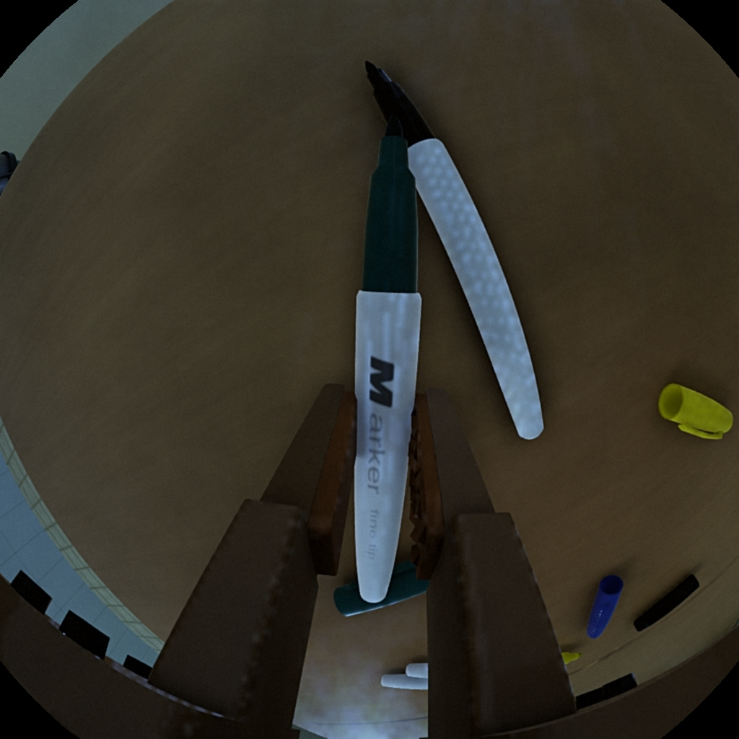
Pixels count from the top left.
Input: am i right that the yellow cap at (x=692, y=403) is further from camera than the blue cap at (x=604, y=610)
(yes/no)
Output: No.
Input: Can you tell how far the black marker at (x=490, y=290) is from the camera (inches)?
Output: 2.9 in.
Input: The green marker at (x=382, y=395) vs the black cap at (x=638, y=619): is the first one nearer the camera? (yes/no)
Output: Yes.
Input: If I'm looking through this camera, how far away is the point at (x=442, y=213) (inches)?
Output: 2.8 in.
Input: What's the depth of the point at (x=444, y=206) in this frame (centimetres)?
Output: 7.1 cm.
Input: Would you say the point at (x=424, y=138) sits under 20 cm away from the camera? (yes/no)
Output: Yes.
